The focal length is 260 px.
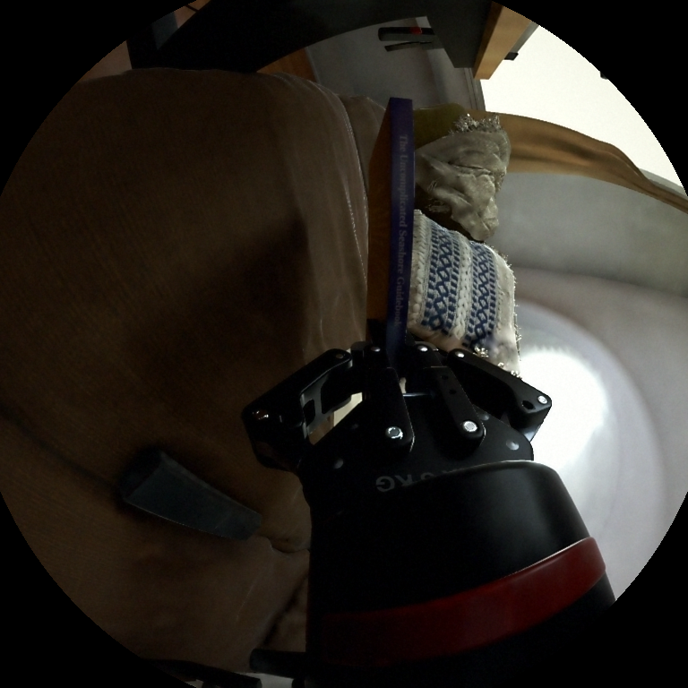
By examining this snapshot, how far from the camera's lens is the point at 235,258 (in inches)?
6.48

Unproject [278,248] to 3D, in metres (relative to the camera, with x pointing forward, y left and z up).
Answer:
(0.205, 0.056, 0.081)

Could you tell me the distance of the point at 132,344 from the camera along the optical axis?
108mm

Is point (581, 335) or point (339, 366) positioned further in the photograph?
point (581, 335)

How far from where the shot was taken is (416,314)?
50.0cm

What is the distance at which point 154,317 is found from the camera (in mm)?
119

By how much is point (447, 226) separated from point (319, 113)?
868 mm

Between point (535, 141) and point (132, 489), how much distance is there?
147.3 centimetres

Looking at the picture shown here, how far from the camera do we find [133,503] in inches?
4.11

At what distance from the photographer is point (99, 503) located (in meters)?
0.092

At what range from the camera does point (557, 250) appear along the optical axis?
1115 millimetres

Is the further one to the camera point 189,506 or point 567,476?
point 567,476

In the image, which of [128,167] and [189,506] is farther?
[189,506]

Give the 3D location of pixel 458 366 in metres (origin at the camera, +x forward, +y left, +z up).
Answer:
(0.116, -0.055, -0.011)

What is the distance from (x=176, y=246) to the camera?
0.396 feet

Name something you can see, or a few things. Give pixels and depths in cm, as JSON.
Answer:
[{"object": "purple guidebook", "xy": [390, 308], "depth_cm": 12.5}, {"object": "fringed grey-beige fabric", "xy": [477, 165], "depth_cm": 69.2}, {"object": "dark remote", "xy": [164, 495], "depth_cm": 12.4}]

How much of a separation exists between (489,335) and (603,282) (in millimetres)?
1452

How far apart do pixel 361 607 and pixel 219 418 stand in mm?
183
